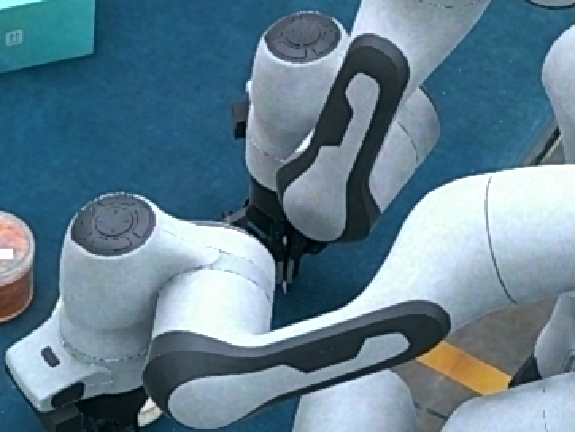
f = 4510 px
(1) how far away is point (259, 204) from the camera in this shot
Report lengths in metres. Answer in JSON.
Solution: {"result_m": 4.25}
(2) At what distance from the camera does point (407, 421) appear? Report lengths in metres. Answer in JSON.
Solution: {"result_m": 3.80}
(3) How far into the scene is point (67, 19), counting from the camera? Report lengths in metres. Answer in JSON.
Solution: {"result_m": 4.51}
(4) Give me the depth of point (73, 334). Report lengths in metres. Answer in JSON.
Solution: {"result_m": 3.80}
